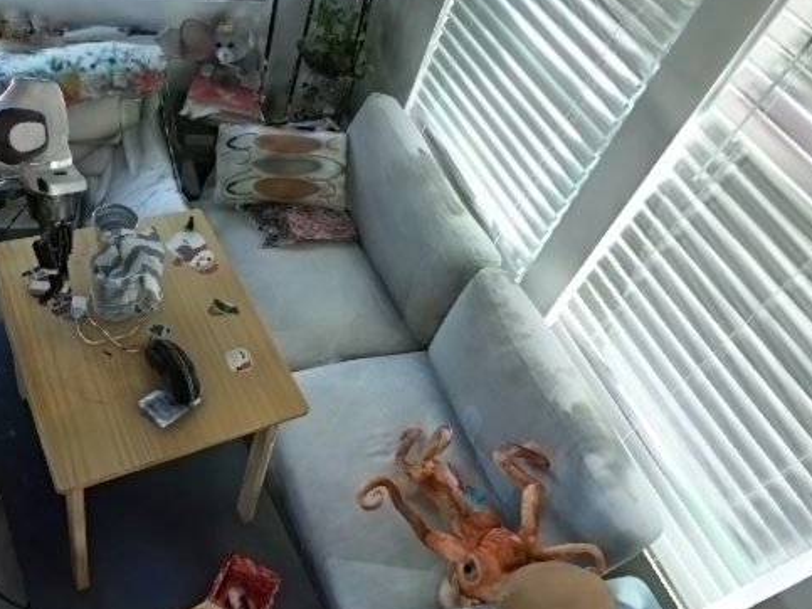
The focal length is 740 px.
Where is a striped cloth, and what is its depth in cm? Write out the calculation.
Pixel: (133, 249)
Edge pixels: (96, 265), (162, 269)
Span in pixels = √((162 - 96)² + (269 - 265)²) = 66 px
Actual span ≈ 13.1 cm
Depth = focal length · actual span / span in pixels = 740 · 13.1 / 66 = 146.9 cm
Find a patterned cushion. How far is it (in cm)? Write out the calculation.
Pixel: (298, 167)
Edge pixels: (215, 164), (344, 168)
Span in pixels = √((344 - 215)² + (168 - 164)²) = 129 px
Actual span ≈ 45.6 cm
Depth = focal length · actual span / span in pixels = 740 · 45.6 / 129 = 261.6 cm
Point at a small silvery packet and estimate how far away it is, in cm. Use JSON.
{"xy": [160, 404], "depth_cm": 139.3}
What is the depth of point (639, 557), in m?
1.962
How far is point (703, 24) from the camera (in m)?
1.601
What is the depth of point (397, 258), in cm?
240.1
